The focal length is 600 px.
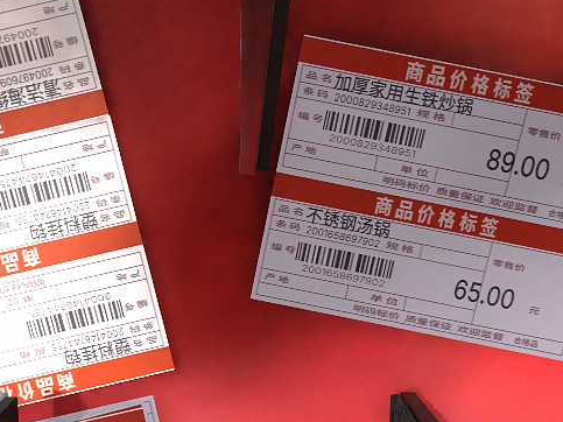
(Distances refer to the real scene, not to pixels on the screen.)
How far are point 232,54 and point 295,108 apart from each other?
0.02 meters

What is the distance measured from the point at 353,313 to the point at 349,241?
0.02 m

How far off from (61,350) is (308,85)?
10.4 cm

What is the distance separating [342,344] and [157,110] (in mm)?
88

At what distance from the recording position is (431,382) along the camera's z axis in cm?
18.4

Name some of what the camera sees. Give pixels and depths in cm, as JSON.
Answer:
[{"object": "white label", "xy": [384, 119], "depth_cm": 16.9}]

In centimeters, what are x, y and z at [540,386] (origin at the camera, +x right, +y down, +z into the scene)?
(7.7, 5.2, 18.4)

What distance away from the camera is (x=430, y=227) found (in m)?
0.17

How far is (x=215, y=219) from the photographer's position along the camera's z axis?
175mm

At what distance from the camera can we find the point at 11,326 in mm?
170

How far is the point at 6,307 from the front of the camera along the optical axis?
6.67 inches

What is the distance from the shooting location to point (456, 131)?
0.557 ft

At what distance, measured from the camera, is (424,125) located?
169mm

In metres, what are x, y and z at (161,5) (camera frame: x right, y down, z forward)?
(-0.033, -0.056, 0.163)

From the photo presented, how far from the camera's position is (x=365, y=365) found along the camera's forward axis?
0.18 m
